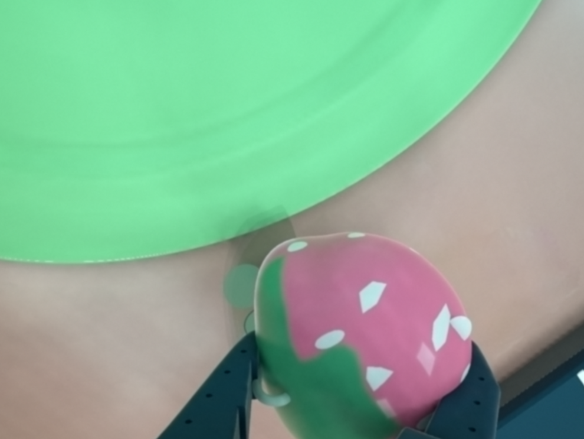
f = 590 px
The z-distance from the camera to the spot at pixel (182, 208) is 18 centimetres.
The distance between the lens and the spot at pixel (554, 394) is 25 centimetres.
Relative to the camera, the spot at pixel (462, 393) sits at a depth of 14 centimetres.
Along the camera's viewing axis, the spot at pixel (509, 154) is 21 centimetres out.
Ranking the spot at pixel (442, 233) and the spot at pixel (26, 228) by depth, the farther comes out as the spot at pixel (442, 233).
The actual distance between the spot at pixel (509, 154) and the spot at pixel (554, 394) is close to 11 centimetres.
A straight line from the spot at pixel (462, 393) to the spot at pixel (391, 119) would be 8 centimetres long.
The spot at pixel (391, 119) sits 18 centimetres from the camera.
